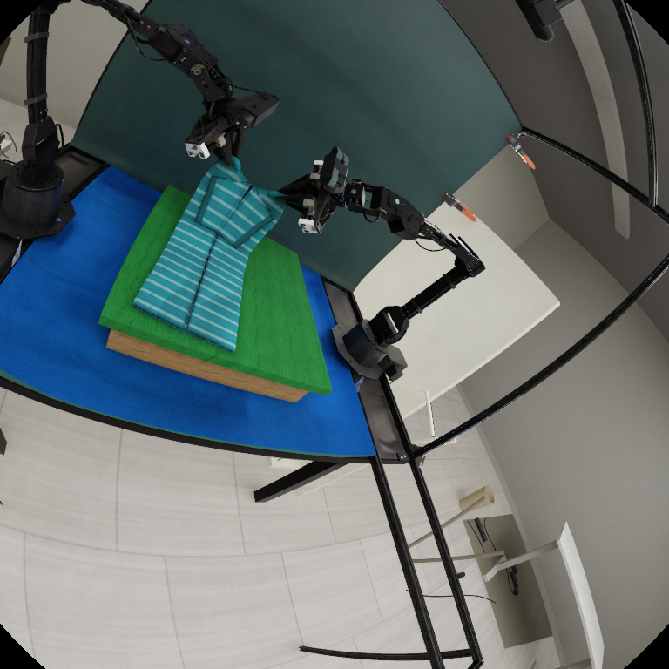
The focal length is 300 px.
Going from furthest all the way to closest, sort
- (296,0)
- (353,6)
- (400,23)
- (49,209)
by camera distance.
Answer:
(400,23) > (353,6) > (296,0) > (49,209)

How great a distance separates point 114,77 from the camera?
45.6 centimetres

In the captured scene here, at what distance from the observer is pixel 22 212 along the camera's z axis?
0.30 meters

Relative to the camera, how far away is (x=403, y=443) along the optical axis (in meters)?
0.83

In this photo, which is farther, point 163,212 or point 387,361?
point 387,361

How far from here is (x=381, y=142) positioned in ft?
2.70

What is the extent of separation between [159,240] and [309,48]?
64.9 centimetres

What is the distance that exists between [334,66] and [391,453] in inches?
42.73

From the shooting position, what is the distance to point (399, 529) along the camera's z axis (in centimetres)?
57.5

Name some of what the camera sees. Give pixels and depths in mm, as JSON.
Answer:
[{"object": "green platform", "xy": [267, 351], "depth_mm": 540}]

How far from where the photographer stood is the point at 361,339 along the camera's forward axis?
846mm

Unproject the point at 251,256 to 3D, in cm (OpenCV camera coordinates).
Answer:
(-20.3, -19.0, 70.9)

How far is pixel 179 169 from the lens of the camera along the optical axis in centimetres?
73.2

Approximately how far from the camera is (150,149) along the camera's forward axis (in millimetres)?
656

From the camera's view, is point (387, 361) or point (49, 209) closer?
point (49, 209)

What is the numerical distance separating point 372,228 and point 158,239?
30.27 inches

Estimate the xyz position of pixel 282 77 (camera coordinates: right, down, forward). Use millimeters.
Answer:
(-141, -698, 614)

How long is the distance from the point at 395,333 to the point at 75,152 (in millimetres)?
1118
